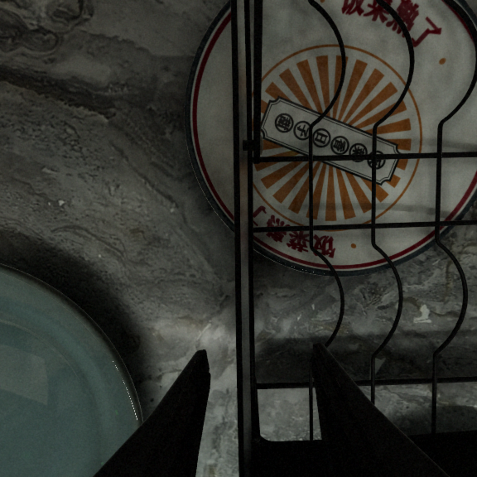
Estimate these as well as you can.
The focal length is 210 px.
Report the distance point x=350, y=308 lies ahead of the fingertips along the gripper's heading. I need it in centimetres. Around 4.5 cm to go.
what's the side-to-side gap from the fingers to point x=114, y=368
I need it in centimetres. My estimate is 8.2 cm left.
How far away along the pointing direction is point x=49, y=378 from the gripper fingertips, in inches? About 0.9 in, forward only.
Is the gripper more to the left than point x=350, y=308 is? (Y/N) Y
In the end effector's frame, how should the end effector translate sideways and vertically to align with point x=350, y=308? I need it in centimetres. Move 6.3 cm right and 1.4 cm down.
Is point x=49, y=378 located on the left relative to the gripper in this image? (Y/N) Y
